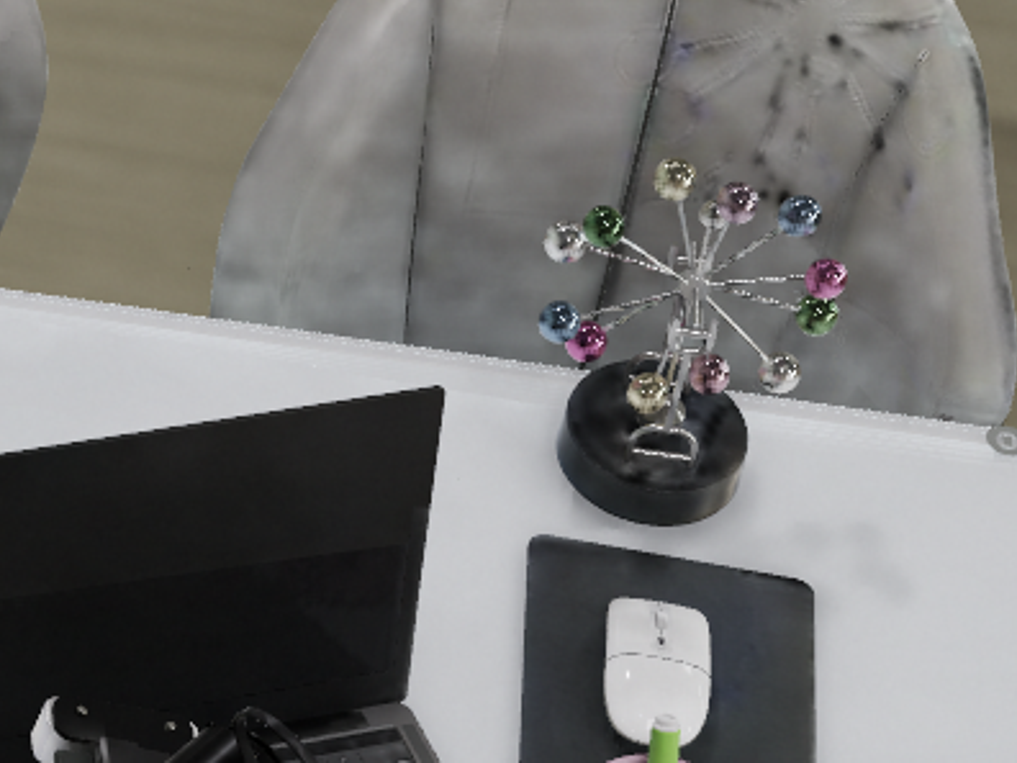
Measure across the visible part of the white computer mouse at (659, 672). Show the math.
Real span ≈ 5.5 cm
Edges: (606, 670), (708, 675)
Span in pixels = √((708 - 606)² + (675 - 670)²) = 102 px
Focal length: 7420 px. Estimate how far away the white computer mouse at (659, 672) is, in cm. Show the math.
Depth = focal length · real span / span in pixels = 7420 · 5.5 / 102 = 400.1 cm
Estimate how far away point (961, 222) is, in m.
4.18
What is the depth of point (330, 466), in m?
3.79
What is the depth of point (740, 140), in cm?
426.4
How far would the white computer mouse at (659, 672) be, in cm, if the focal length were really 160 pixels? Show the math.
Depth = focal length · real span / span in pixels = 160 · 5.5 / 102 = 8.6 cm
